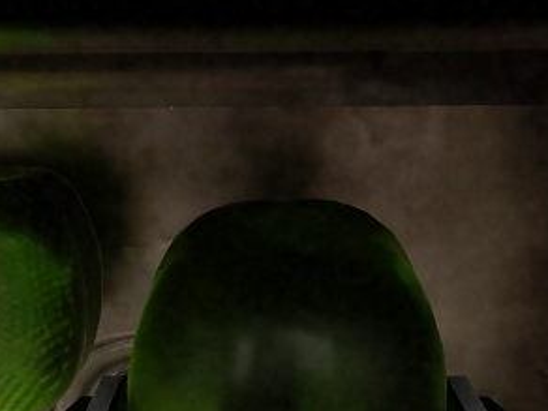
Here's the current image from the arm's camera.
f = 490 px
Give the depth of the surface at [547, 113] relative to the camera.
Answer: 218 mm
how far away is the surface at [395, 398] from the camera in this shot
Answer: 94 mm
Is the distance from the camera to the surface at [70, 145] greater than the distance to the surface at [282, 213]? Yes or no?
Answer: yes
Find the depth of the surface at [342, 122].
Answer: 217 mm
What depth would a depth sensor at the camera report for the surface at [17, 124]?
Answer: 215 mm
